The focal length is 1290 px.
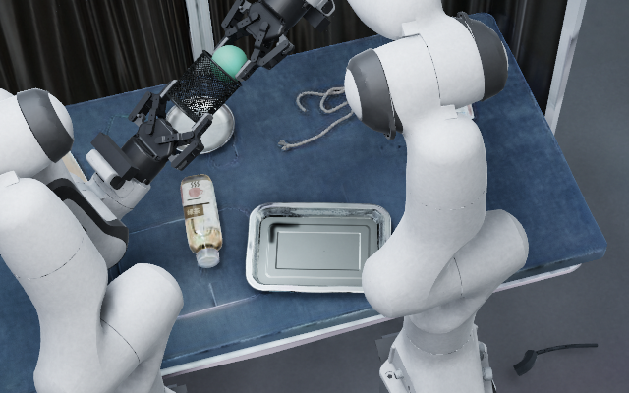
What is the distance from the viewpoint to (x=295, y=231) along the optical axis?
91.66 inches

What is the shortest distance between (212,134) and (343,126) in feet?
0.820

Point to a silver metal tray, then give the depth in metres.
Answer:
[299, 261], 2.294 metres

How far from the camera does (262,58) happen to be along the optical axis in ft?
6.880

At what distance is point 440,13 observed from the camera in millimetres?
1703

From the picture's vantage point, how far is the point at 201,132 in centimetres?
212.2

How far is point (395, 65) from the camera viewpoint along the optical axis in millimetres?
1655

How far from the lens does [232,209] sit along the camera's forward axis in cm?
235.8

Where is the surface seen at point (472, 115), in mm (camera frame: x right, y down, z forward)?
(302, -155, 2458)

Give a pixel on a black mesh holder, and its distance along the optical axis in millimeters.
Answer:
[228,94], 2121 millimeters

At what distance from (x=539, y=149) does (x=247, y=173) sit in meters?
0.550

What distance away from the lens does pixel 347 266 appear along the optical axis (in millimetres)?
2286

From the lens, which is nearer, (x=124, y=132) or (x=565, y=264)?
(x=565, y=264)

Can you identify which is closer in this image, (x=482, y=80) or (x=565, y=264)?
(x=482, y=80)

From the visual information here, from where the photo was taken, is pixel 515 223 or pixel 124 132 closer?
pixel 515 223

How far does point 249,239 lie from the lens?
2303 millimetres

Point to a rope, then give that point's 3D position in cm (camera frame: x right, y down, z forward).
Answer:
[332, 92], at (3.5, -20.1, 249.3)

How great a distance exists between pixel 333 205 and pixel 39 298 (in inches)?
29.59

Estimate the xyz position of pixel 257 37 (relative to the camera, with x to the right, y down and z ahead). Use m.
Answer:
(-0.094, -0.260, 2.104)

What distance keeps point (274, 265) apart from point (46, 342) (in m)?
0.607
